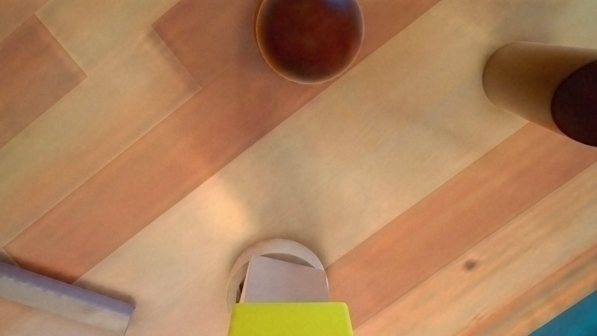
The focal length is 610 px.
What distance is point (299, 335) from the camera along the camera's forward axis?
0.447ft

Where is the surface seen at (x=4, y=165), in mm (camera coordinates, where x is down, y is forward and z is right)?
(-1, 241, -117)

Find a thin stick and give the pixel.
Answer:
(20, 291)

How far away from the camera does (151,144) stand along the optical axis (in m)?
0.240

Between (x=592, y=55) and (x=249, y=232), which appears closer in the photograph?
(x=592, y=55)

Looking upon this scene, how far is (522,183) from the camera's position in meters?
0.246

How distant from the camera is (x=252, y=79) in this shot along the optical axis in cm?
23.4

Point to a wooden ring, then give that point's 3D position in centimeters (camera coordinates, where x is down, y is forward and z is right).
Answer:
(298, 256), at (3.4, 23.5, 0.0)

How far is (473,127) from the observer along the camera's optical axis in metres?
0.240

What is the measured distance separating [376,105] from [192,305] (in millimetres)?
114

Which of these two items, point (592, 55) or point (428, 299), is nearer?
point (592, 55)

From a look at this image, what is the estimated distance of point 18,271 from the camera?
0.248m

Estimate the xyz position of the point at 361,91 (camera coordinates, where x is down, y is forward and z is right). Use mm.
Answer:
(-30, 236, 24)

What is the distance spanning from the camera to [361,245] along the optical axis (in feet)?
0.825

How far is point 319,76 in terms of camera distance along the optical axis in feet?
0.551

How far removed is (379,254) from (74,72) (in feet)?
0.464

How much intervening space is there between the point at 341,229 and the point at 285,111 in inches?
2.13

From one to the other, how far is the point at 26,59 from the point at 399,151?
14.8 centimetres
